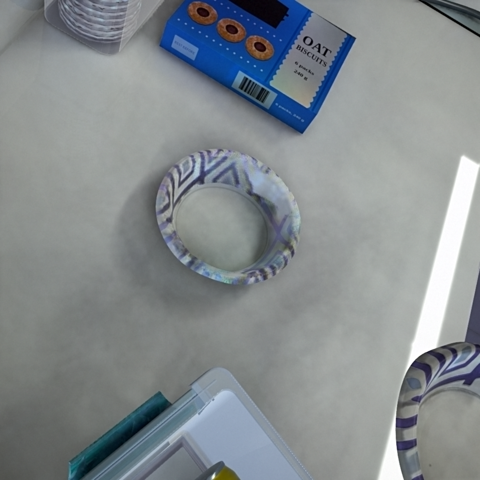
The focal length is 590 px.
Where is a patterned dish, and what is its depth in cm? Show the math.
Position in the image: (240, 210)
Opposite edges: (161, 183), (296, 250)
Apparent size = √((296 - 161)² + (250 - 183)²) = 151 px
Real size ≈ 14.9 cm
Depth = focal length · real size / apparent size = 590 · 14.9 / 151 = 58.2 cm
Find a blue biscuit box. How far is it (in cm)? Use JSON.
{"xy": [253, 40], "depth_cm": 68.8}
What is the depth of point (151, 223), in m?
0.592
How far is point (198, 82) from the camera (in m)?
0.688
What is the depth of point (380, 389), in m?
0.597
